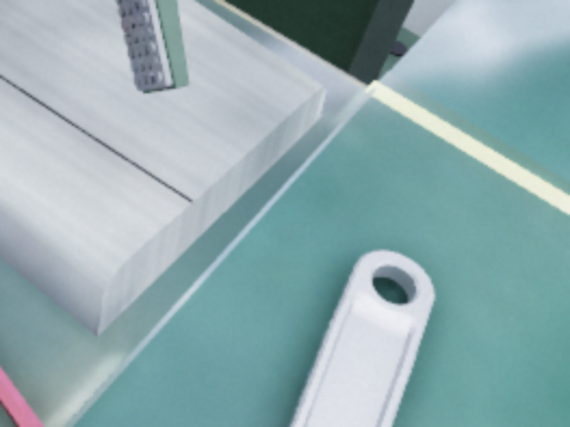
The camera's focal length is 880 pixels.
1. Ranking point (358, 360) and point (514, 5) by distance from the camera, which comes out farther?
point (514, 5)
2. What distance is point (464, 248) from the camera at in meters? A rough figure will do. Leave out the unit.
0.34
3. Next: point (395, 317) or point (480, 46), which is closer to the camera?
point (395, 317)
4. Depth reading at point (408, 306) in meters? A rough figure will do. Leave out the unit.
0.30
5. How far off is point (395, 317) from point (514, 5) in meters? A rough figure will do. Leave out the unit.
0.22
6. Point (31, 113) — depth in meters? A rough figure will do. Leave out the unit.
0.29
7. Work out how far point (480, 46) is from point (408, 306). (Unit: meters) A rough figure will do. Leave out the unit.
0.17
